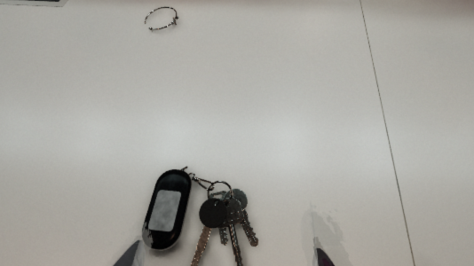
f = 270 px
Operator: How far is the spot at column 64, row 246 from where the picture was taken, in cm? Leave out the unit.
Robot: 24.8
Operator: Which gripper-frame move puts the fingers right at the spot at column 243, row 264, in cm? Leave out the unit. Positive means left and up and forward.
Robot: -0.4, -13.6, 7.5
Operator: Suppose you drive the end effector forward by 40 cm. Would you still come up short of the spot at column 78, row 137? Reply YES or NO.
Robot: NO
